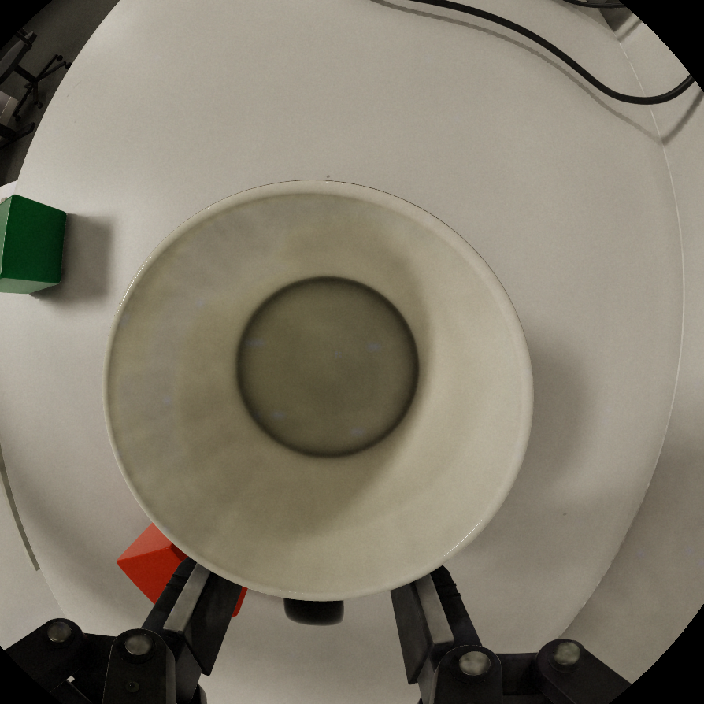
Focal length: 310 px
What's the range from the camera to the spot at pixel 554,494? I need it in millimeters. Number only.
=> 152
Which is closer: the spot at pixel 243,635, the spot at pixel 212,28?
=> spot at pixel 212,28
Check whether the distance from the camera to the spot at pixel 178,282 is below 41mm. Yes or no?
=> No.
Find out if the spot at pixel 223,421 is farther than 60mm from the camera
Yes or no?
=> Yes.
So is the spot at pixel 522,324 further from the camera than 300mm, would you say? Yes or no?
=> No.
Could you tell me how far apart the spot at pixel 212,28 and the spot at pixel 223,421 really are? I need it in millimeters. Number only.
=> 269
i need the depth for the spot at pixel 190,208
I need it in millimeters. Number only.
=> 133
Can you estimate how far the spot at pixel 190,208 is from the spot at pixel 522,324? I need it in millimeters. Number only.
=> 182
